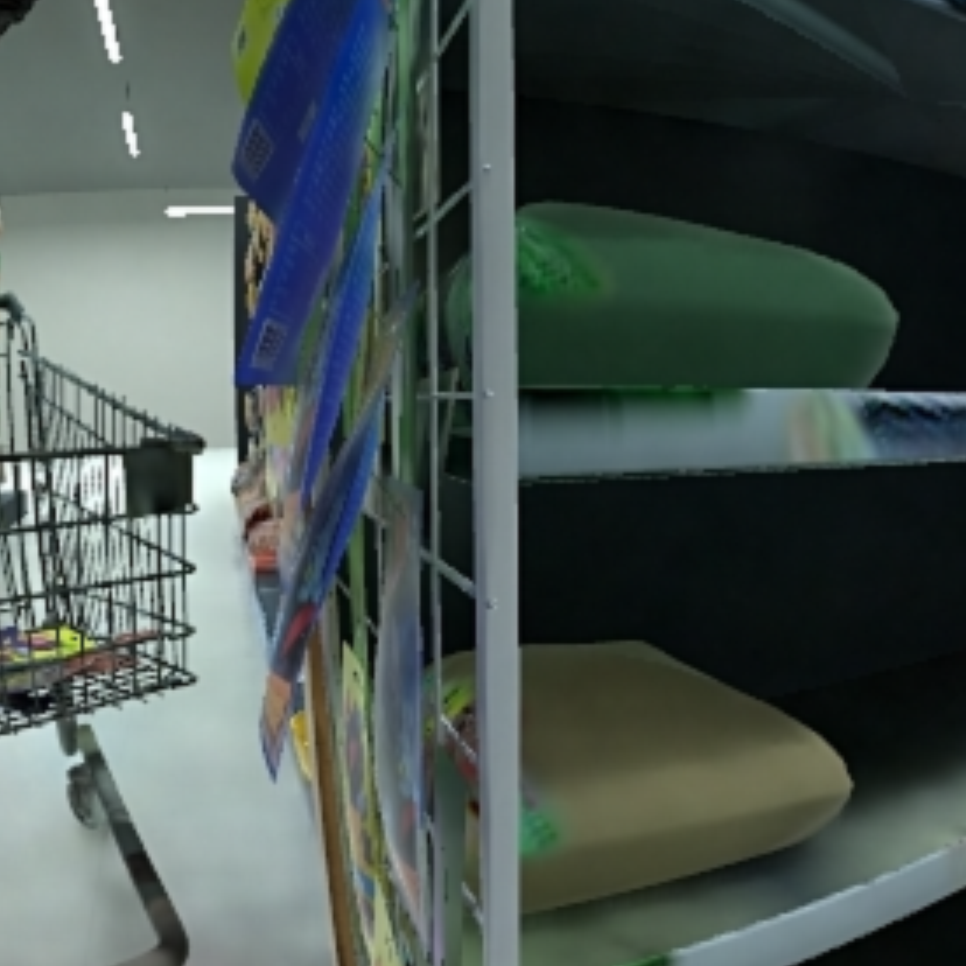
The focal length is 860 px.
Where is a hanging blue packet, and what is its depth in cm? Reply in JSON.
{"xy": [348, 99], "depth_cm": 25.2}
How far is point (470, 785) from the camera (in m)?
0.42
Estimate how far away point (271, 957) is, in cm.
99.9
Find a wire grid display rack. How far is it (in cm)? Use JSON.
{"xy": [498, 957], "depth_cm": 29.3}
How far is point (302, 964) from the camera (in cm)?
98.9
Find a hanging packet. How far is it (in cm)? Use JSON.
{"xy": [404, 722], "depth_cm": 27.4}
